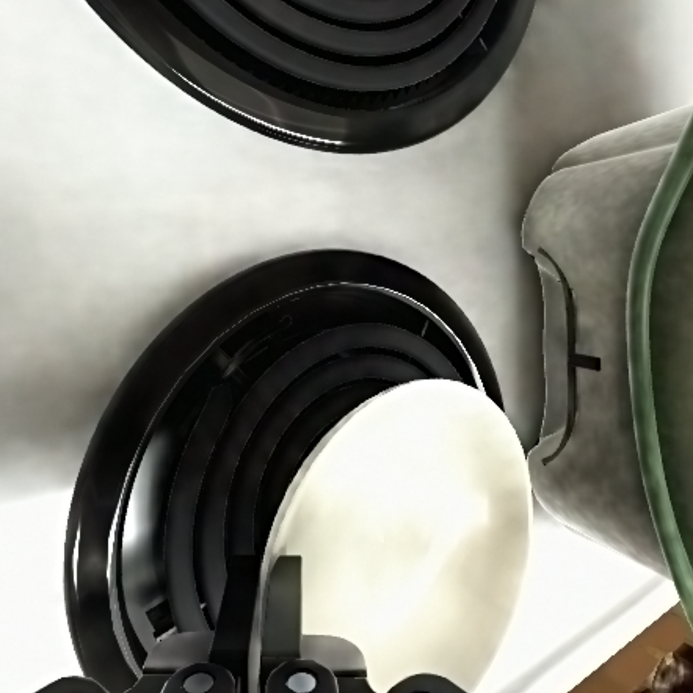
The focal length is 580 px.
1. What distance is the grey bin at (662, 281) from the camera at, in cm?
I'd estimate 22.7 cm.
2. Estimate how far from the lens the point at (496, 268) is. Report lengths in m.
Close to 0.270 m.
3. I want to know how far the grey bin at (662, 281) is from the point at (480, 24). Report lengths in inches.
Best guess: 5.0 in.
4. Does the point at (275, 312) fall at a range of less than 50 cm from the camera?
Yep
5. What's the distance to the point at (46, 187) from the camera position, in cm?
That's 15.5 cm.
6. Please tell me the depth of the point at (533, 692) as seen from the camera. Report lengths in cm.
31.1 cm, roughly.
